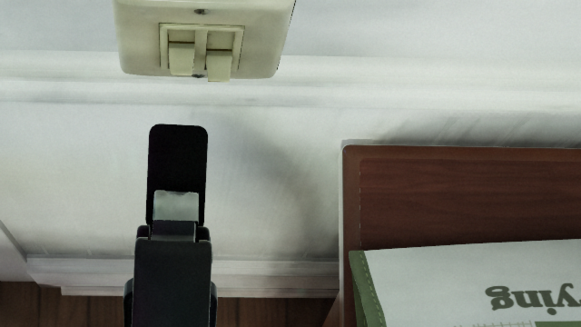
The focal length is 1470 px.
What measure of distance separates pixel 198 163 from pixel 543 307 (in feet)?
1.301

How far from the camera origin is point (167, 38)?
594 millimetres

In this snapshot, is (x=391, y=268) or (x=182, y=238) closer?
(x=182, y=238)

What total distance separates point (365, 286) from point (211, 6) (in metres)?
0.387

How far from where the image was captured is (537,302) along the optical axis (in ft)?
2.916

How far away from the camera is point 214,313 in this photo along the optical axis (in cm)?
55.0

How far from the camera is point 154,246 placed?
1.686 feet

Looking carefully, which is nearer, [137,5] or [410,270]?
[137,5]

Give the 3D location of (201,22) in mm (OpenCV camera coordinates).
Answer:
(-35, -55, 570)

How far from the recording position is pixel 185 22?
57.0 centimetres

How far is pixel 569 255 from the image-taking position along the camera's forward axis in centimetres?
93.4

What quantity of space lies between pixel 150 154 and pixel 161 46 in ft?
0.229

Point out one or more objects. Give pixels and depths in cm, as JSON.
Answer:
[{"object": "light switch toggle", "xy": [184, 64], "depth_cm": 60.2}]

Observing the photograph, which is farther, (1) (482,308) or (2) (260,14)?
(1) (482,308)

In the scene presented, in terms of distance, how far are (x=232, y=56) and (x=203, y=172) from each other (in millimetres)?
83

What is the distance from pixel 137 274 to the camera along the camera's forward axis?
512 millimetres

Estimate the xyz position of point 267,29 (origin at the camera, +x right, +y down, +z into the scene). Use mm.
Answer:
(-9, -53, 581)

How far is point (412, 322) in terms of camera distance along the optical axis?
87.7 centimetres
